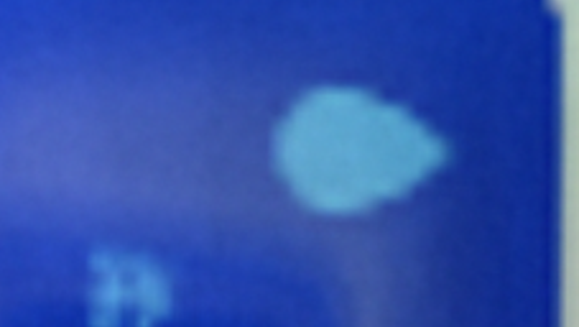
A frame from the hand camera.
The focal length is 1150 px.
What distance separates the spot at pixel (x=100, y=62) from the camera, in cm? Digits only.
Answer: 7.8
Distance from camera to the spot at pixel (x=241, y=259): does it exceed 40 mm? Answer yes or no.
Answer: yes
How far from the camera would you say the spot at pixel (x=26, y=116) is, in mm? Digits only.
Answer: 78
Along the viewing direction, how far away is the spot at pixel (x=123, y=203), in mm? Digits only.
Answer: 78
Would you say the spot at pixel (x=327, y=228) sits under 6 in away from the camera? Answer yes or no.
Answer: yes
